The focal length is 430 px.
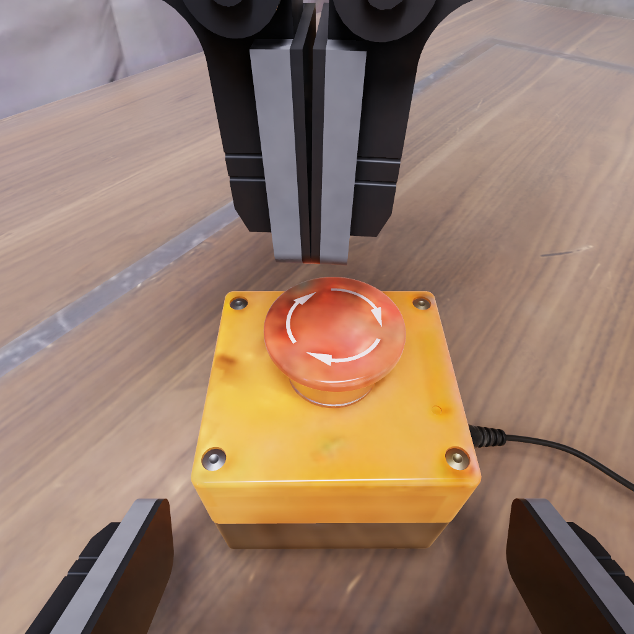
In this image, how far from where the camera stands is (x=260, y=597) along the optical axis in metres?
0.146

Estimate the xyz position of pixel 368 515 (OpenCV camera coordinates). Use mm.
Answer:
(15, 59, 126)

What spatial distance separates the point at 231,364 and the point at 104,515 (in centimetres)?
8.8

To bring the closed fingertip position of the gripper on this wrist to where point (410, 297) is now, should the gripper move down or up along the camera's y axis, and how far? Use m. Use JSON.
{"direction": "up", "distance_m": 0.059}

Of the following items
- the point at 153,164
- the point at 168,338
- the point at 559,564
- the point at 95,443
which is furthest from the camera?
the point at 153,164

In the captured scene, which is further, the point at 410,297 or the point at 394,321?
the point at 410,297

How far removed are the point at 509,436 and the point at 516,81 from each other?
0.439 metres

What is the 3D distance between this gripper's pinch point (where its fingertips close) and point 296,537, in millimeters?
40

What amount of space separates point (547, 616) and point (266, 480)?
0.223ft

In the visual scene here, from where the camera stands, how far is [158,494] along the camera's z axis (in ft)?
0.555

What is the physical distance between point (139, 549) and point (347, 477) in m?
0.050

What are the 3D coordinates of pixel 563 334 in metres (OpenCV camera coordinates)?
(0.130, 0.009, 0.225)

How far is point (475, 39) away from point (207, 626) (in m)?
0.666

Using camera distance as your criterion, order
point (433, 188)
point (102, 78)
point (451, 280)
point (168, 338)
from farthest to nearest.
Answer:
point (102, 78)
point (433, 188)
point (451, 280)
point (168, 338)

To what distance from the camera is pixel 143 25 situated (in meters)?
0.450

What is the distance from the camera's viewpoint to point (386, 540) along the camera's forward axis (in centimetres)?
14.7

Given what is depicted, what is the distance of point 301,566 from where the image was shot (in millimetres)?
153

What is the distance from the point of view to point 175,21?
18.46 inches

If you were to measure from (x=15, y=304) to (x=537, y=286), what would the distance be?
0.297m

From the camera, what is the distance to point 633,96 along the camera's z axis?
43.4 cm

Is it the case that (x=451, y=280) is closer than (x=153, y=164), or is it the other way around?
(x=451, y=280)

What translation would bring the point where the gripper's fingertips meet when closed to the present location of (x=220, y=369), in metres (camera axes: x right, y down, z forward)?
(-0.036, -0.036, 0.018)

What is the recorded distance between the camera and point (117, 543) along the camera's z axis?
0.088 m

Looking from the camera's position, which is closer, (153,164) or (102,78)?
(153,164)

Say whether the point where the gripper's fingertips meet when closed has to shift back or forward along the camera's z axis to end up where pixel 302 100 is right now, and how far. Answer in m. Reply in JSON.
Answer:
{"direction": "back", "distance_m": 0.057}

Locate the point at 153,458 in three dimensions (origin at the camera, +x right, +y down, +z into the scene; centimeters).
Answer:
(-6.9, 5.9, 17.9)

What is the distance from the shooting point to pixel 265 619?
142 mm
